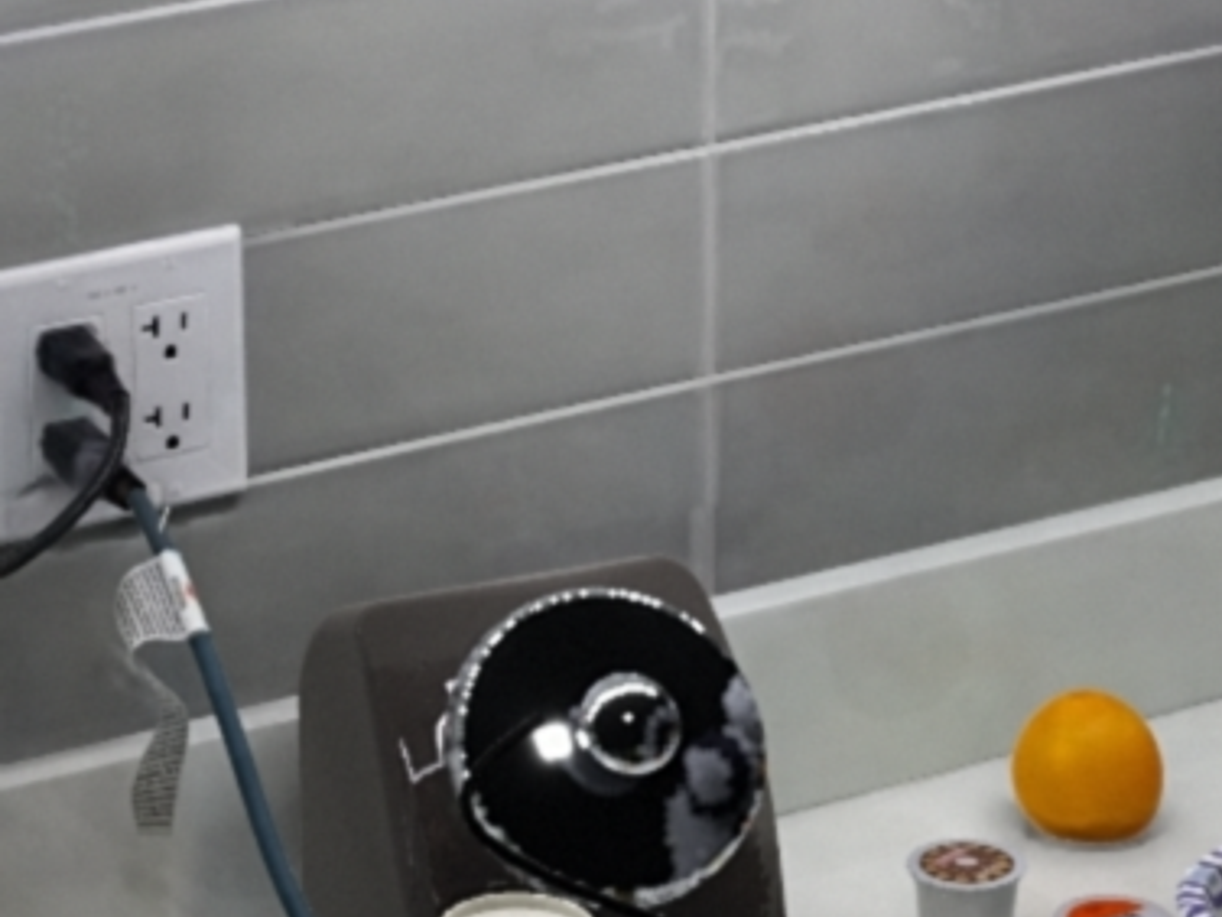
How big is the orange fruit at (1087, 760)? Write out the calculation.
True span ≈ 6.5 cm
Endpoints: (1087, 690), (1087, 841)
Span in the image = 841 − 690 = 151 px
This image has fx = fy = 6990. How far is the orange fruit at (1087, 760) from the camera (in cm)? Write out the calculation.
Distance = focal length × true span ÷ span in the image = 6990 × 6.5 ÷ 151 = 300.9 cm
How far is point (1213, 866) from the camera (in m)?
2.921
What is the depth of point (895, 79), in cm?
296.8
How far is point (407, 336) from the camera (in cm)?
287.0
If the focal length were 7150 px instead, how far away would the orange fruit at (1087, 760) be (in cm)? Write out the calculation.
Distance = focal length × true span ÷ span in the image = 7150 × 6.5 ÷ 151 = 307.8 cm
